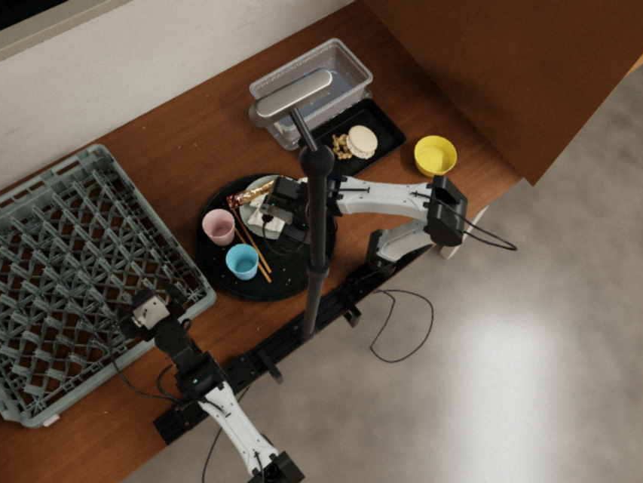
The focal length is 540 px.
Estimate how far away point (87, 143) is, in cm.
147.9
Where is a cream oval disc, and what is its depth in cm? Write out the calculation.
Location: (357, 137)
Edge pixels: (351, 127), (374, 150)
Size in the image = sqrt((374 - 351)**2 + (150 - 127)**2) = 33 px
Actual size ~ 9.1 cm
Distance = focal length * actual size / size in the image = 540 * 9.1 / 33 = 148.9 cm
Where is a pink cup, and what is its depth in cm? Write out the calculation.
Location: (222, 219)
Edge pixels: (207, 213), (233, 239)
Size in the image = sqrt((233 - 207)**2 + (239 - 213)**2) = 37 px
Actual size ~ 9.0 cm
Distance = focal length * actual size / size in the image = 540 * 9.0 / 37 = 131.4 cm
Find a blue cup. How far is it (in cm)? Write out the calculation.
Location: (239, 260)
Edge pixels: (242, 243), (242, 279)
Size in the image = 279 - 243 = 36 px
Actual size ~ 8.7 cm
Distance = focal length * actual size / size in the image = 540 * 8.7 / 36 = 130.5 cm
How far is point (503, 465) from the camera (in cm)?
197.3
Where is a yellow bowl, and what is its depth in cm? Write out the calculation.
Location: (438, 161)
Edge pixels: (414, 156), (456, 156)
Size in the image = 456 - 414 = 42 px
Actual size ~ 11.9 cm
Distance = focal length * actual size / size in the image = 540 * 11.9 / 42 = 153.0 cm
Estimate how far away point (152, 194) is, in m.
1.442
